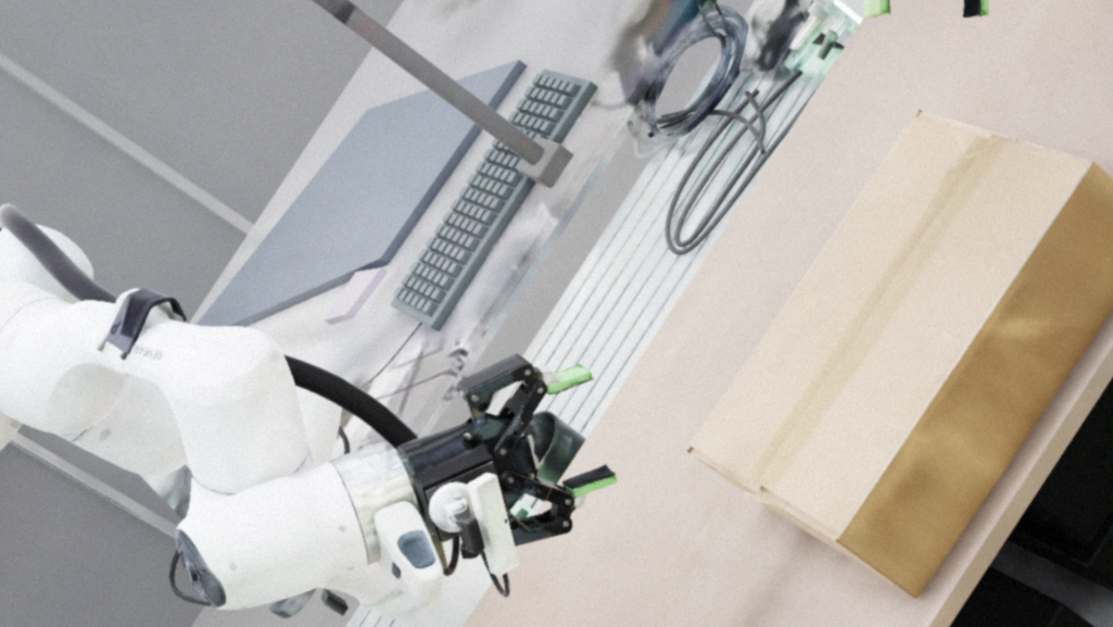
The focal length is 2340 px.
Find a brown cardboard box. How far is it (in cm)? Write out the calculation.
Pixel: (887, 408)
Edge pixels: (799, 528), (1055, 150)
Apparent size = √((1055 − 799)² + (528 − 150)²) = 457 px
Physical size ≈ 35.6 cm
Distance from the camera = focal length × physical size ÷ apparent size = 2340 × 35.6 ÷ 457 = 182.3 cm
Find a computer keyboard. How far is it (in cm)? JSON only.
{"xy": [425, 284], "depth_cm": 291.3}
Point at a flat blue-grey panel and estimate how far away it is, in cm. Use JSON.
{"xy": [382, 198], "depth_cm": 316.4}
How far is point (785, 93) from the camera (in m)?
2.67
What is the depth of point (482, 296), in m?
2.83
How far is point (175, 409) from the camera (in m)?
1.81
